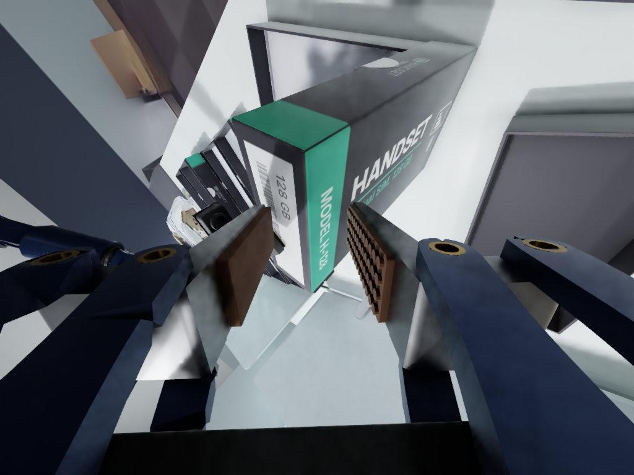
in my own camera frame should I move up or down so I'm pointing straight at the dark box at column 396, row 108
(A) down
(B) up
(B) up
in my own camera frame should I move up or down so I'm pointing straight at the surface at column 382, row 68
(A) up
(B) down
(A) up
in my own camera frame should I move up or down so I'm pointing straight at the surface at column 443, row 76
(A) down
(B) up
(B) up
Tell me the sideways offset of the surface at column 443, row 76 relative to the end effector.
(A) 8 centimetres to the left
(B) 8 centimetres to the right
(B) 8 centimetres to the right
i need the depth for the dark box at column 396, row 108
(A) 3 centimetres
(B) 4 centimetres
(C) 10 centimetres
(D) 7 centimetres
(C) 10 centimetres
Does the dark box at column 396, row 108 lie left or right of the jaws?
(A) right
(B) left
(A) right
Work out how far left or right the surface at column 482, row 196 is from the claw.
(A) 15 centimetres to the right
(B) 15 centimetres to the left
(A) 15 centimetres to the right
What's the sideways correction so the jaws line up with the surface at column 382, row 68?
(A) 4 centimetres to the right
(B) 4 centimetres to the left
(A) 4 centimetres to the right
